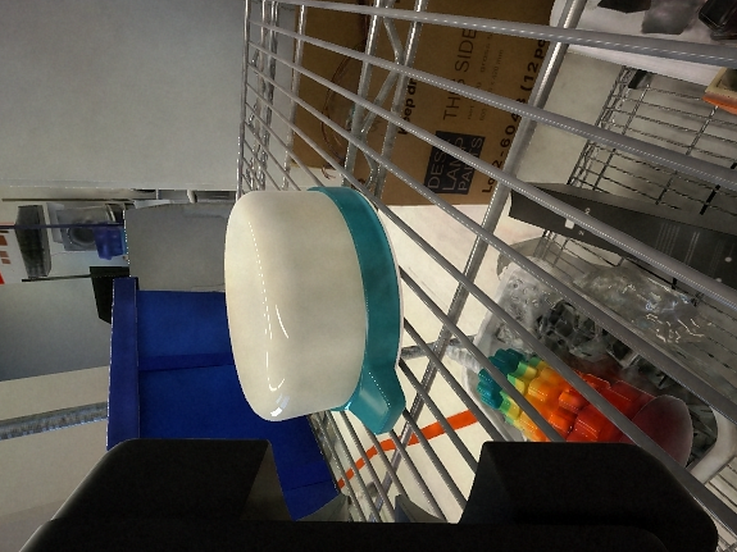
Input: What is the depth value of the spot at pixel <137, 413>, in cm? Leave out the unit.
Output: 26.5
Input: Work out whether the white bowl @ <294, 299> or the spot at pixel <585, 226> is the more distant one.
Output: white bowl @ <294, 299>
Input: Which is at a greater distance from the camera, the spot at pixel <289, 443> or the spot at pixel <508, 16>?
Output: spot at pixel <508, 16>
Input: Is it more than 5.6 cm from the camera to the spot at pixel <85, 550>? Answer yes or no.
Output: No
